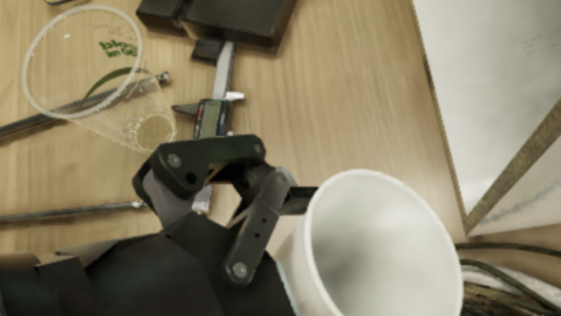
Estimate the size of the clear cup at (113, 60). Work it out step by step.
True span ≈ 8.7 cm
Endpoints: (87, 128), (131, 17)
Span in pixels = sqrt((131 - 87)^2 + (128 - 17)^2) = 119 px
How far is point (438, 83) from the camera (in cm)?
35.7
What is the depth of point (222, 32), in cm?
40.6
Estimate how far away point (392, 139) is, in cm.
36.7
